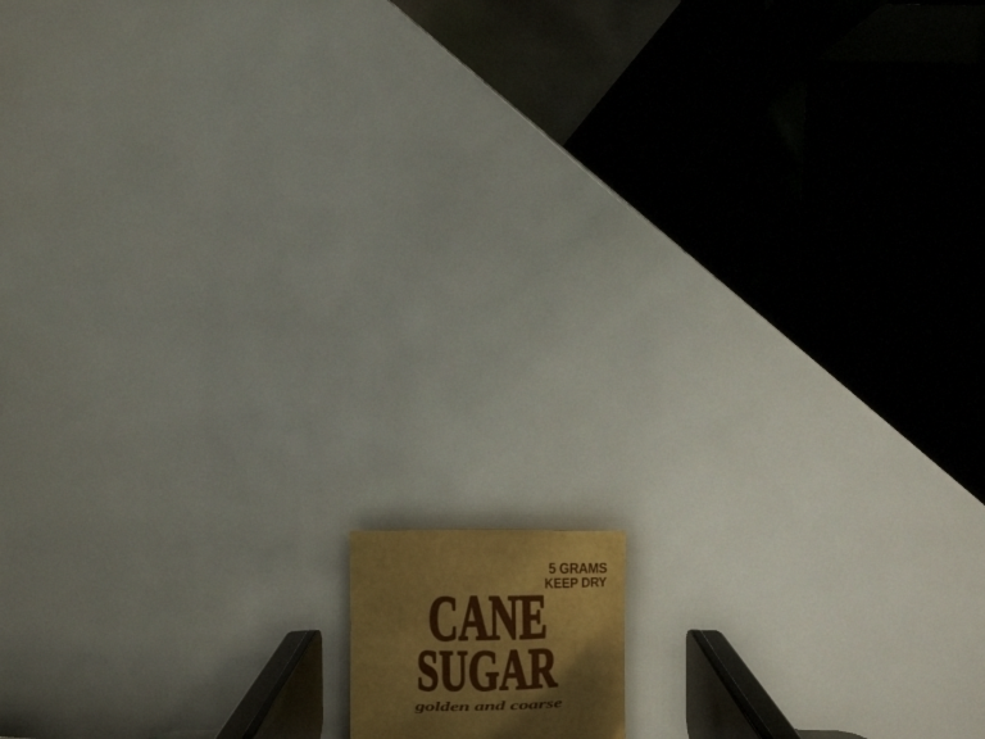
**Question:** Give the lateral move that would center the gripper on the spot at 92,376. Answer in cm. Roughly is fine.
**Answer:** 9 cm left

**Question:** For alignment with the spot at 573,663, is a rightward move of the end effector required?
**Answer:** yes

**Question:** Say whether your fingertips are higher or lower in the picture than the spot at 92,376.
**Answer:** lower

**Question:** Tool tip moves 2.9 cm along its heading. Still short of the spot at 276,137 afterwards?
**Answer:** no

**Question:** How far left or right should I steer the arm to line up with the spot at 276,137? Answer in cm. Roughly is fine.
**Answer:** 5 cm left

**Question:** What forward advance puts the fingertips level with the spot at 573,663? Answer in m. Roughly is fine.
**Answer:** ~0.01 m

